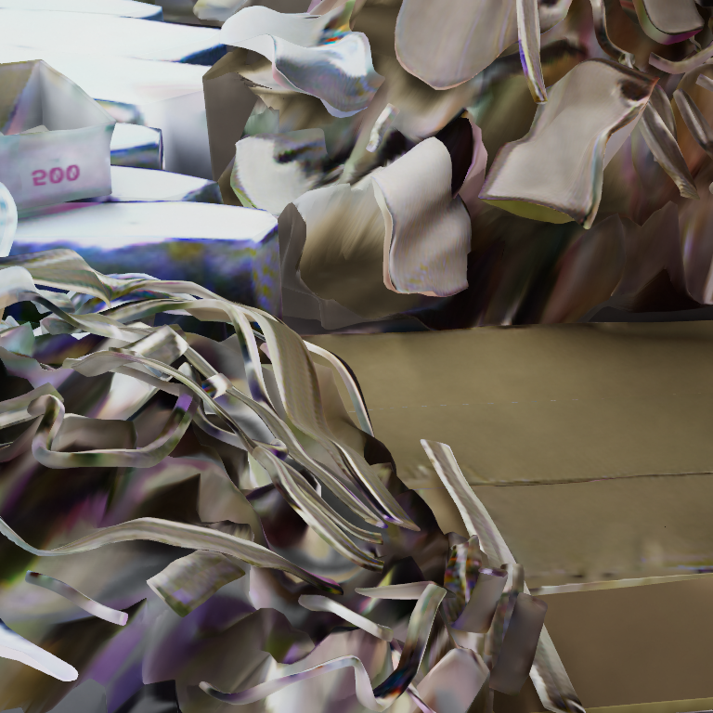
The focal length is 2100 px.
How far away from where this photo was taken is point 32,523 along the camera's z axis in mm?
876

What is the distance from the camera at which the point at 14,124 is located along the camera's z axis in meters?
1.421

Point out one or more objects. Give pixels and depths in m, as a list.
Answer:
- folded off-white sheet (426, 232): 1.335 m
- loose strap (109, 535): 0.860 m

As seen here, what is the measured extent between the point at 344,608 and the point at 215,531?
0.245 ft

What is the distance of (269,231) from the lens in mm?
1308

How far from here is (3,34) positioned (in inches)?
64.80

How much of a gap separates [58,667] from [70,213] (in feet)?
1.805

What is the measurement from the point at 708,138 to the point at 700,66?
4.6cm

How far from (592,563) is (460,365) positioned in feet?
0.787

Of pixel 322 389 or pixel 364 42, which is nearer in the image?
pixel 322 389

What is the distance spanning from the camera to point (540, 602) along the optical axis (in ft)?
3.059

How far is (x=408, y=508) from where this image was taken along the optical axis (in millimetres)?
1019

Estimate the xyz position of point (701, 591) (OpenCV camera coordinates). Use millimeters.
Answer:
(175, 119, 1063)

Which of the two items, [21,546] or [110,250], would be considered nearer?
[21,546]

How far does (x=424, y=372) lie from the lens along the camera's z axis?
50.51 inches

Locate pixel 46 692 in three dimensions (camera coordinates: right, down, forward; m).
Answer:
(-0.124, 0.134, 0.838)

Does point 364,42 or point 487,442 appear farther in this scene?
point 364,42

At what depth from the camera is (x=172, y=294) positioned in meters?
1.198
